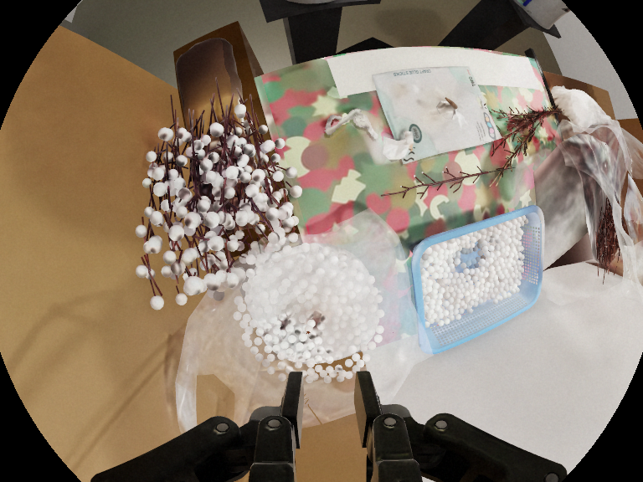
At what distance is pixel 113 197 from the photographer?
202 millimetres

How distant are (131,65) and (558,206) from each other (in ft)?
2.821

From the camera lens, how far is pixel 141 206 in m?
0.251

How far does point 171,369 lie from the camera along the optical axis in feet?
0.653

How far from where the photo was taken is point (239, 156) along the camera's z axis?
0.239m

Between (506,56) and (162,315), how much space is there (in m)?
0.738

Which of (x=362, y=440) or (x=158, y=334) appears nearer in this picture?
(x=362, y=440)

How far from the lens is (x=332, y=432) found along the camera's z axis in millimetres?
233

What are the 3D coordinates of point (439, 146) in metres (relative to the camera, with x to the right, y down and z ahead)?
(0.181, -0.145, 0.306)

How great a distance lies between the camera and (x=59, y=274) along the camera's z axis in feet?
0.361

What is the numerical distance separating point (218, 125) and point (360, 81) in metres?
0.214

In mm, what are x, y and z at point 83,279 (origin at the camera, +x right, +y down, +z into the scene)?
(-224, 36, 136)

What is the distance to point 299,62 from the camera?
50.9 cm

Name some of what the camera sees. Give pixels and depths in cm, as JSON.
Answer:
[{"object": "flat rectangular glue packaging", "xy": [431, 116], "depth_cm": 30.0}, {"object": "crumpled white scrap", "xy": [391, 145], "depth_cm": 30.6}, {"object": "blue plastic basket", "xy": [535, 213], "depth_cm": 27.6}]

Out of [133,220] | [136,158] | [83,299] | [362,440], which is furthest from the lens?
[136,158]

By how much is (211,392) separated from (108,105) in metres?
0.441

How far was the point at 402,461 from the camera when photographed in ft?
0.135

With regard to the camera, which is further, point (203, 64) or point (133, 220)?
point (203, 64)
